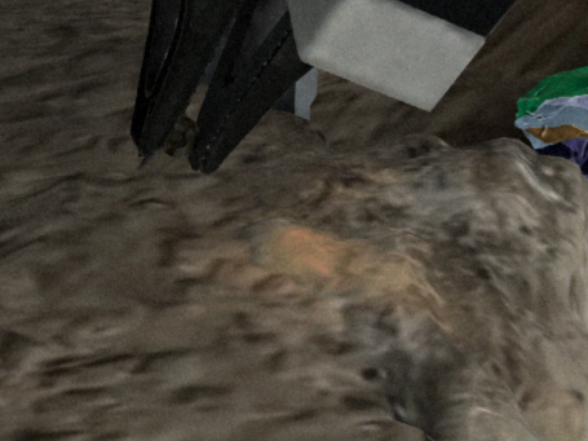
[INFO] nearer item, point column 341, row 417 vs point column 566, row 387: point column 341, row 417
[INFO] point column 228, row 362 → point column 536, row 378 length: 11.9 centimeters
[INFO] camera range to point column 88, row 308: 66.4 centimeters
[INFO] range point column 341, row 417 to point column 566, row 387: 12.6 centimeters
[INFO] depth order point column 495, row 248 vs point column 228, row 362 - farther: point column 495, row 248
[INFO] lens-to-point column 414, row 265 distance: 70.6 centimeters
[INFO] camera depth of point column 536, row 378: 69.1 centimeters
